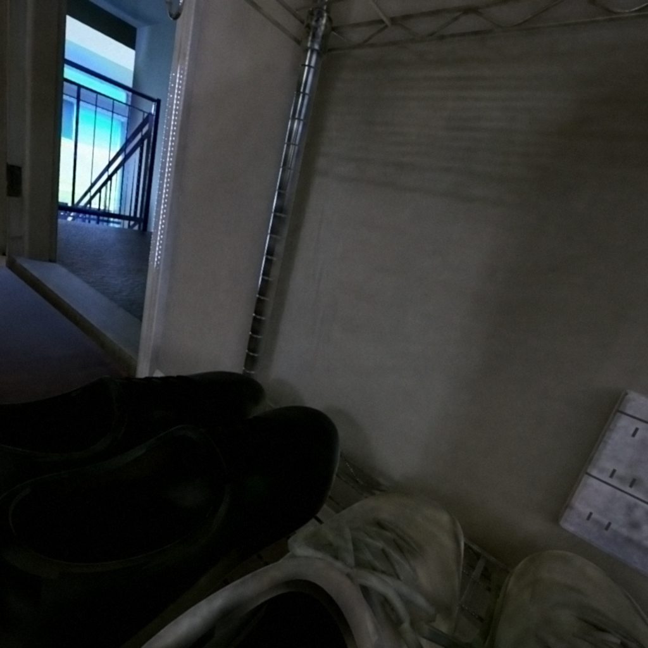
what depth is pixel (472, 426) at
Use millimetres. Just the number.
337
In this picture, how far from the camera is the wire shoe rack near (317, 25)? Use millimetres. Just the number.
358
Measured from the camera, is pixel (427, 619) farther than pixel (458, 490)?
Nope
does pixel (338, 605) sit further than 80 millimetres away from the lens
Yep
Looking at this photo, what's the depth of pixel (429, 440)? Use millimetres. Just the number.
363
